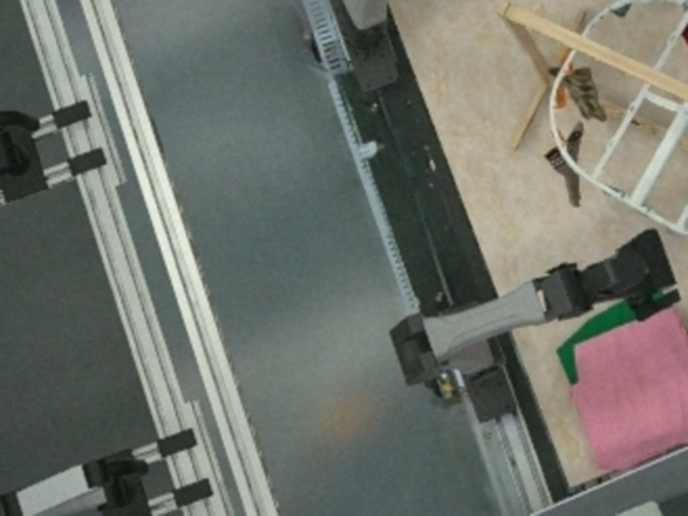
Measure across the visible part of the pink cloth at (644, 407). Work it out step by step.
Physical size ~ 22.4 cm
Edges: (615, 328), (662, 452)
Size in pixels = sqrt((662 - 615)**2 + (452 - 328)**2) = 133 px
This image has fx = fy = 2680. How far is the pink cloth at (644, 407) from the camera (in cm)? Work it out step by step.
Distance = focal length * physical size / size in pixels = 2680 * 22.4 / 133 = 451.4 cm
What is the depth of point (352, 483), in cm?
454.7
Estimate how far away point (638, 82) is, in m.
4.65
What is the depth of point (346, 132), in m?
4.66
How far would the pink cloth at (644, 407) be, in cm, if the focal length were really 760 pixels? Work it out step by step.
Distance = focal length * physical size / size in pixels = 760 * 22.4 / 133 = 128.0 cm
